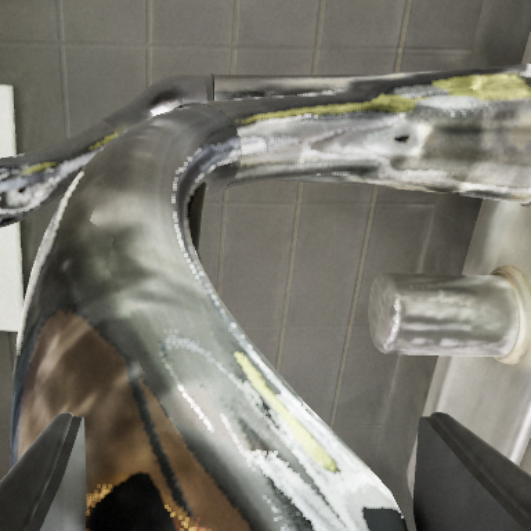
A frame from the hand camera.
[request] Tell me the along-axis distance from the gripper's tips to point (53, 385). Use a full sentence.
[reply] The approach depth from the fingertips to point (53, 385) is about 18 millimeters.
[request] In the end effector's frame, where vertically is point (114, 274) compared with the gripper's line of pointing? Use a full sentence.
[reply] The up/down move of the end effector in its own frame that lines it up with point (114, 274) is 14 millimeters up.
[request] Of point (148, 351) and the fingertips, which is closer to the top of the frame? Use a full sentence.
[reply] Point (148, 351) is nearer the top of the frame than the fingertips.
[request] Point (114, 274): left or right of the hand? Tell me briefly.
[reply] Point (114, 274) lies to the gripper's left.
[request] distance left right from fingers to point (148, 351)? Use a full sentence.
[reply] Compared with the fingertips, point (148, 351) sits off to the side by 11 millimeters left.
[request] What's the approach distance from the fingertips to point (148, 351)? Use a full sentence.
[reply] Counting only the direction the gripper points, point (148, 351) is ahead of the jaw tips by 14 millimeters.
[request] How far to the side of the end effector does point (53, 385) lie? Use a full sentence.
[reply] The off-center distance of point (53, 385) from the gripper centerline is 24 millimeters left.
